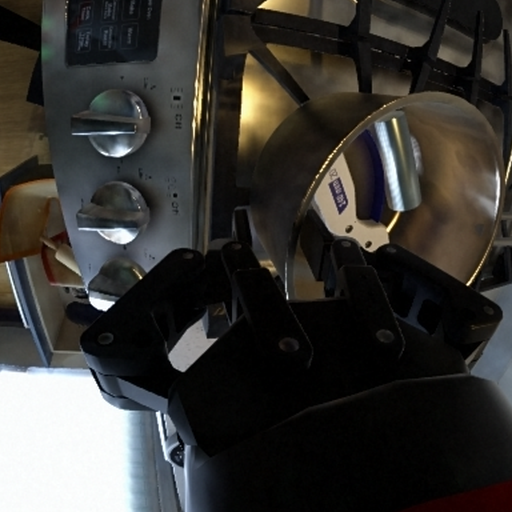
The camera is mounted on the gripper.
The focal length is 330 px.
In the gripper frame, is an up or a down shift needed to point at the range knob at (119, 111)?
up
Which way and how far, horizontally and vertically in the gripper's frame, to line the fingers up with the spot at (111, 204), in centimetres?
left: 11.2, then down: 1.4
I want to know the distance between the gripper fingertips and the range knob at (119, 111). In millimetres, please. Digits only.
135
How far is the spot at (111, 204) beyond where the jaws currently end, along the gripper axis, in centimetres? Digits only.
7.3
